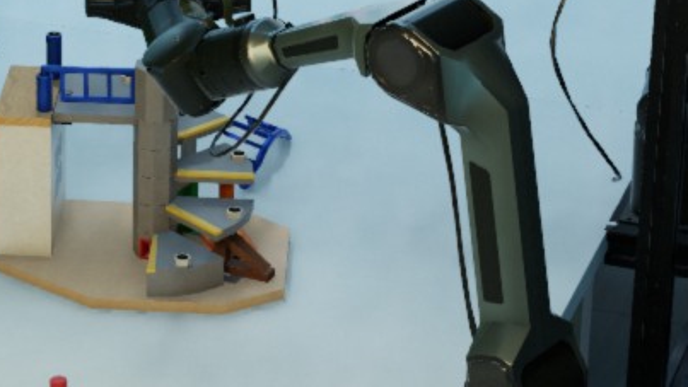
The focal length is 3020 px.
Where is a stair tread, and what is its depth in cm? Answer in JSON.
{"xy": [222, 217], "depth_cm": 277.1}
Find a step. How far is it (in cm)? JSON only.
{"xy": [190, 263], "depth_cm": 274.6}
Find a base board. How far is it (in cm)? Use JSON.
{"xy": [79, 258], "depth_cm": 281.6}
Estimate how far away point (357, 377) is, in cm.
263.4
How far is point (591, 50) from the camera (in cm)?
332.0
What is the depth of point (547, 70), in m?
3.27
